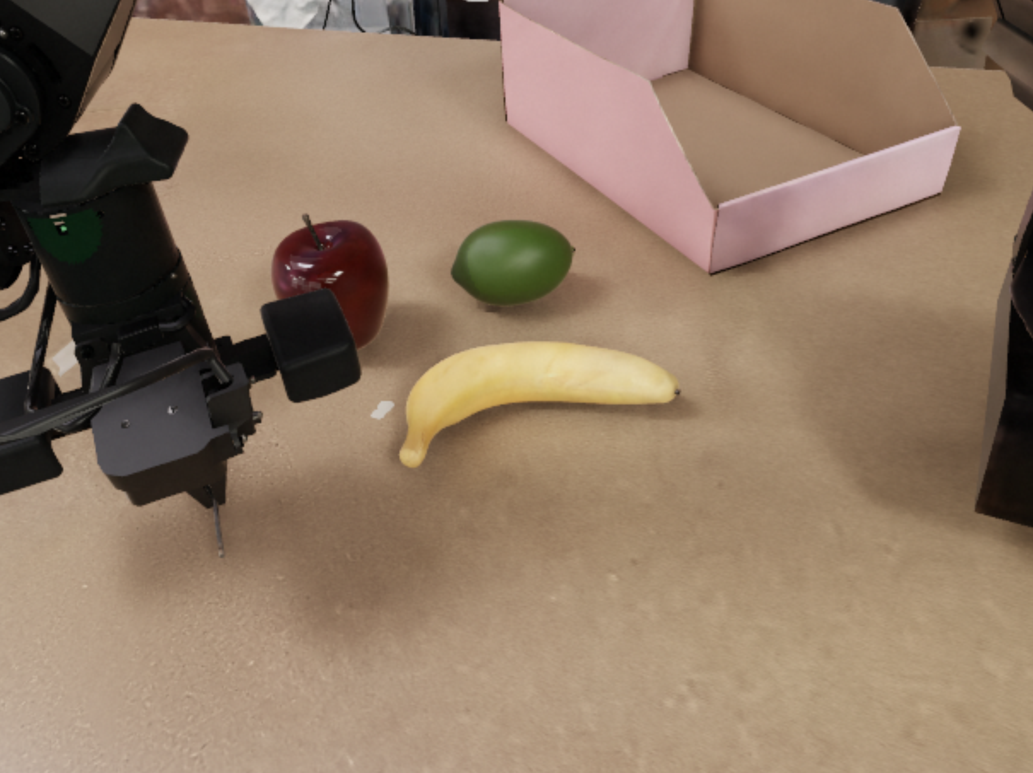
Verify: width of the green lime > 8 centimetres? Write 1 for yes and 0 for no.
0

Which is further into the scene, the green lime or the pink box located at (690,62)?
The pink box is further away.

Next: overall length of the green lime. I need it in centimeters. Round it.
8 centimetres or so.

